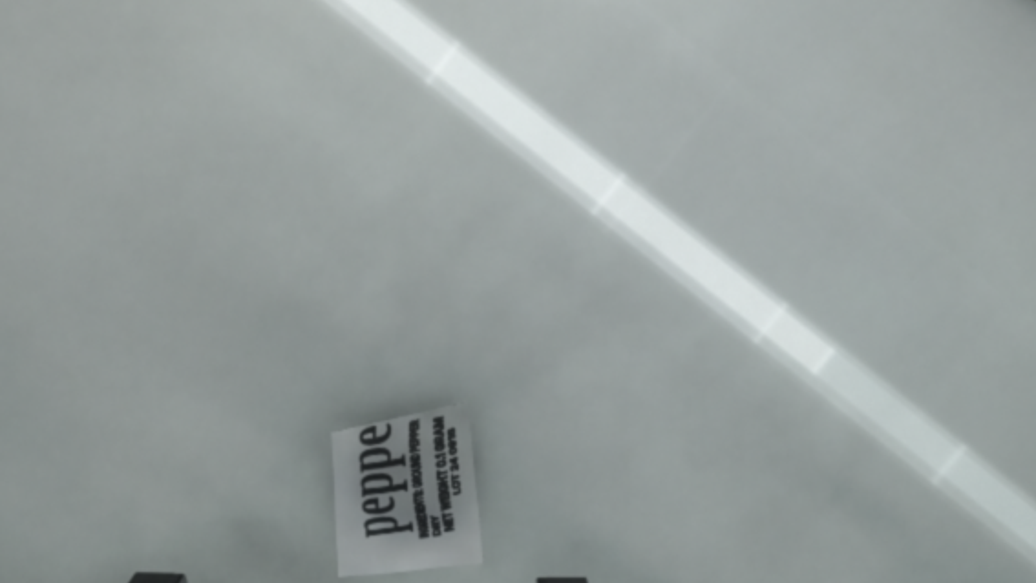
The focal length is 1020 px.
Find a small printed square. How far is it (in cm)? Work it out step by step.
Position in the image: (390, 492)
Edges: (396, 418), (411, 570)
Apparent size = √((411 - 396)² + (570 - 418)²) = 153 px
Physical size ≈ 2.8 cm
Distance = focal length · physical size / apparent size = 1020 · 2.8 / 153 = 18.7 cm
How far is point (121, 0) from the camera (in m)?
0.173
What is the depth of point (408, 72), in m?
0.174
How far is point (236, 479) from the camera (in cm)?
18.1
